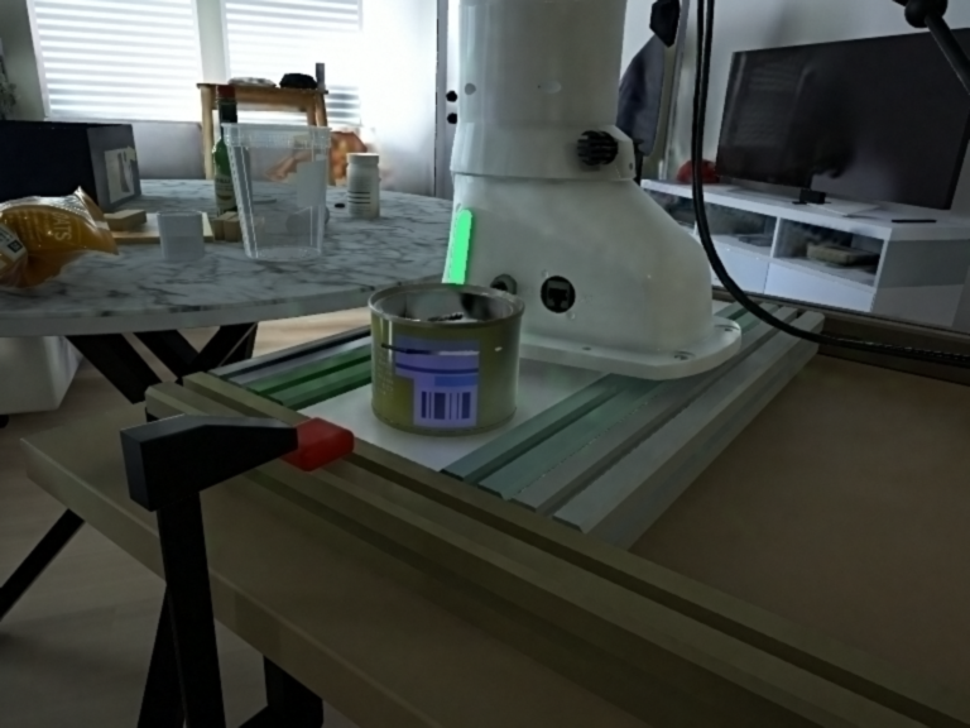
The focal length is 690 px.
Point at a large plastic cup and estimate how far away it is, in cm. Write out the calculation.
Position in the image: (268, 191)
Edge pixels: (271, 261), (276, 124)
Span in pixels = √((276 − 271)² + (261 − 124)²) = 137 px
Physical span ≈ 14.1 cm
Depth = focal length × physical span ÷ span in pixels = 690 × 14.1 ÷ 137 = 71.0 cm
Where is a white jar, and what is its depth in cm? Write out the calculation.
Position in the image: (360, 209)
Edge pixels: (362, 164), (364, 219)
Span in pixels = √((364 − 362)² + (219 − 164)²) = 55 px
Physical span ≈ 8.1 cm
Depth = focal length × physical span ÷ span in pixels = 690 × 8.1 ÷ 55 = 101.6 cm
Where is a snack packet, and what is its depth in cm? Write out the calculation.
Position in the image: (48, 223)
Edge pixels: (46, 197), (60, 274)
Span in pixels = √((60 − 46)² + (274 − 197)²) = 78 px
Physical span ≈ 6.7 cm
Depth = focal length × physical span ÷ span in pixels = 690 × 6.7 ÷ 78 = 59.3 cm
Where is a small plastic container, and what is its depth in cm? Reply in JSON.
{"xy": [178, 233], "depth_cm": 71.1}
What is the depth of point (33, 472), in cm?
39.9
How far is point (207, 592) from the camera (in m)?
0.282
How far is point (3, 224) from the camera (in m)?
0.538
